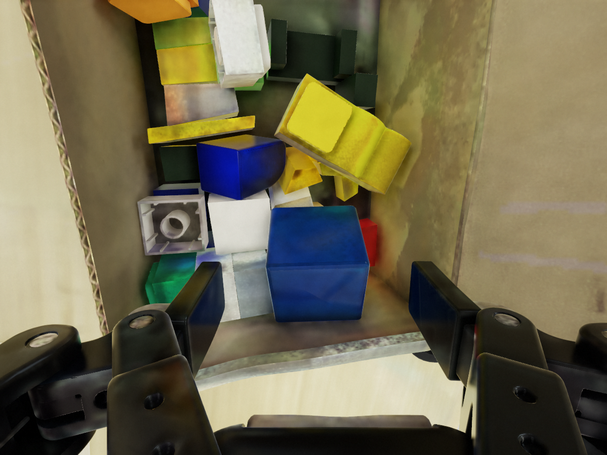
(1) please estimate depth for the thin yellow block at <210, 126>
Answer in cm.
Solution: roughly 16.0 cm
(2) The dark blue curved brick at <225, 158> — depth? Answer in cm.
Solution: roughly 16.2 cm
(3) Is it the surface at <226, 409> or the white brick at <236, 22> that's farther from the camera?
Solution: the surface at <226, 409>
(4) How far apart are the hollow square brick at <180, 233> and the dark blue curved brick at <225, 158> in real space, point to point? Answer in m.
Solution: roughly 0.049 m
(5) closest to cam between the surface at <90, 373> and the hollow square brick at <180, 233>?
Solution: the surface at <90, 373>
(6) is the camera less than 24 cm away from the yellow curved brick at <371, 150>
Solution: yes
